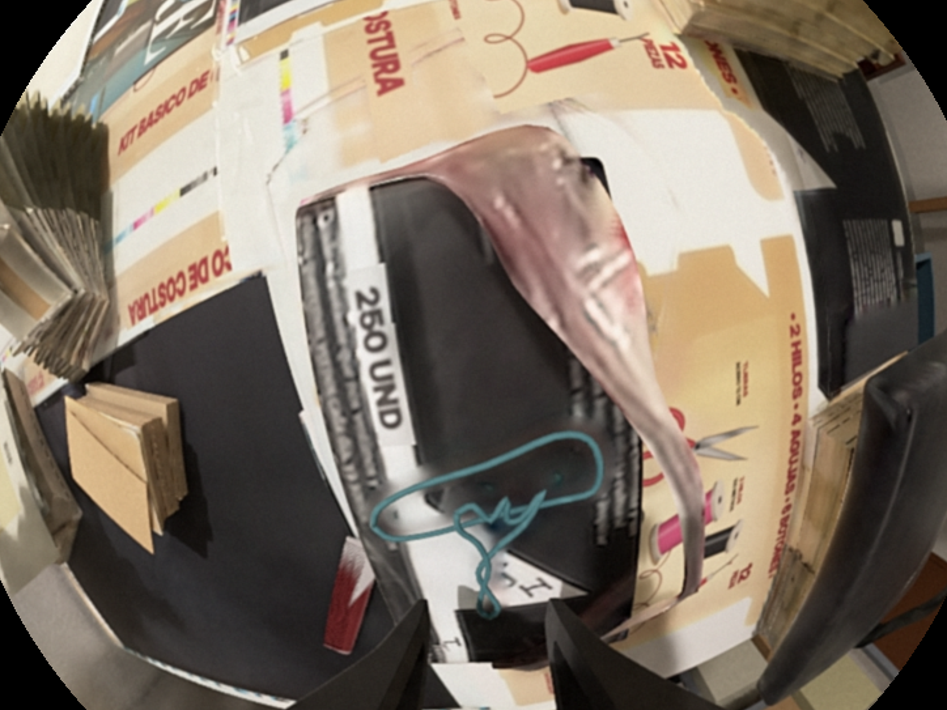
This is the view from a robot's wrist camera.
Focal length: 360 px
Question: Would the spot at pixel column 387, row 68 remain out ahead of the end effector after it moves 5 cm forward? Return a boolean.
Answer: True

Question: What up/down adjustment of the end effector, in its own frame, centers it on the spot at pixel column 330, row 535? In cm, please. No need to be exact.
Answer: 4 cm down.

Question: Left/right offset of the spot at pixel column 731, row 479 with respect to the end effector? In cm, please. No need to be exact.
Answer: 16 cm to the right.

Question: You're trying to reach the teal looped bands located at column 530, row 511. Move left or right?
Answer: Right.

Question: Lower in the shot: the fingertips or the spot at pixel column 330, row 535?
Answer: The fingertips.

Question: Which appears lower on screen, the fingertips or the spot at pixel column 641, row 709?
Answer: The spot at pixel column 641, row 709.

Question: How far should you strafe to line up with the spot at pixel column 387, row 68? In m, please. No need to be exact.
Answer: 0.05 m to the left.

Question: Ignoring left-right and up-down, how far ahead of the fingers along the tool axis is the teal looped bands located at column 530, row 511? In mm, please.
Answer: Approximately 19 mm.

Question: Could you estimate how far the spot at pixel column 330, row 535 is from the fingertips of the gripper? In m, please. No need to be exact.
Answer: Approximately 0.13 m.

